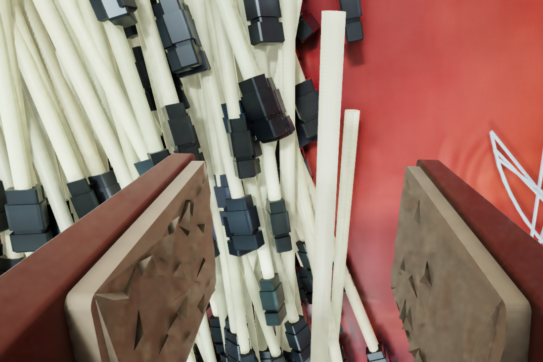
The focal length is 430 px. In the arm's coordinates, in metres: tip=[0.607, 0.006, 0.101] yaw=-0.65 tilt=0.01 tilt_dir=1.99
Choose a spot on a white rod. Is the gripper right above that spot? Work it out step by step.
White rod: at (328, 185)
Spot straight below the gripper: (310, 115)
Offset right in the picture ≈ 0.005 m
Offset up in the picture ≈ -0.003 m
Picture right, in the arm's axes = (cos(yaw), sin(yaw)) = (cos(-0.65), sin(-0.65)) = (0.796, -0.605)
Picture up, in the arm's axes = (-sin(yaw), cos(yaw)) = (0.605, 0.796)
Move = offset right * picture right + offset up * picture up = 0.005 * (0.796, -0.605) + (-0.003) * (0.605, 0.796) = (0.002, -0.005) m
Goal = tip + move = (0.607, 0.006) + (0.002, -0.005) = (0.609, 0.001) m
Distance to move = sqrt(0.002^2 + (-0.005)^2) = 0.005 m
Lined up (within 0.02 m)? 0.005 < 0.02, so yes
